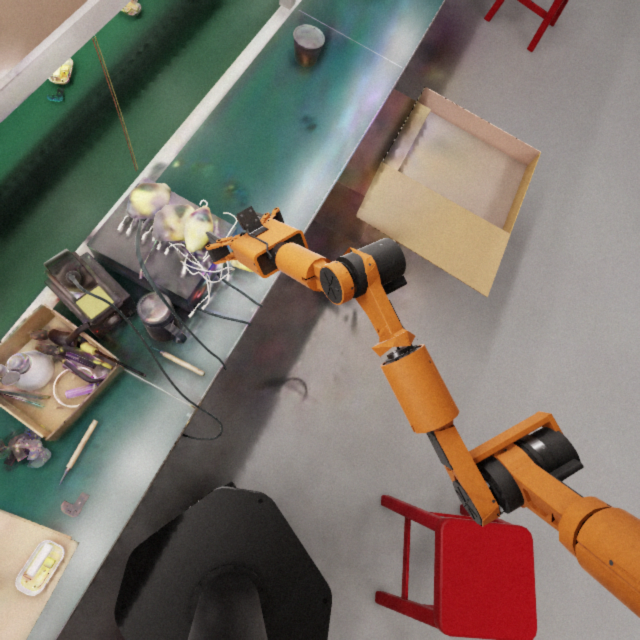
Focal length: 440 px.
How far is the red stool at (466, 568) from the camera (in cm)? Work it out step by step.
Real size ≈ 39.2 cm
Edges: (403, 564), (534, 574)
Size in pixels = √((534 - 403)² + (574 - 564)²) = 131 px
Depth = focal length × real size / size in pixels = 440 × 39.2 / 131 = 131.7 cm
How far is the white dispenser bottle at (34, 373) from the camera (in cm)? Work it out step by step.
Real size ≈ 7.9 cm
Edges: (31, 390), (40, 352)
Size in pixels = √((40 - 31)² + (390 - 352)²) = 39 px
Depth = focal length × real size / size in pixels = 440 × 7.9 / 39 = 89.1 cm
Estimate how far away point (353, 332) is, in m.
1.872
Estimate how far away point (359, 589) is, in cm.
156.4
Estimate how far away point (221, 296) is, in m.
1.041
